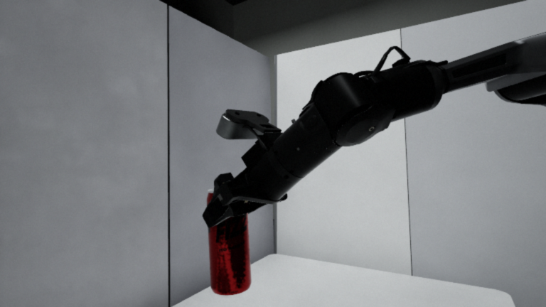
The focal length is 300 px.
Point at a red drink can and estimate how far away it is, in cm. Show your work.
Position in the image: (236, 267)
Opposite edges: (209, 257), (250, 255)
Span in the image = sqrt((250 - 209)^2 + (257 - 255)^2) = 41 px
Actual span: about 5.6 cm
Distance = focal length * actual span / span in the image = 300 * 5.6 / 41 = 41.0 cm
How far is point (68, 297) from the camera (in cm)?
47.3
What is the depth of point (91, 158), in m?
0.512
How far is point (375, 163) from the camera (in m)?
0.836
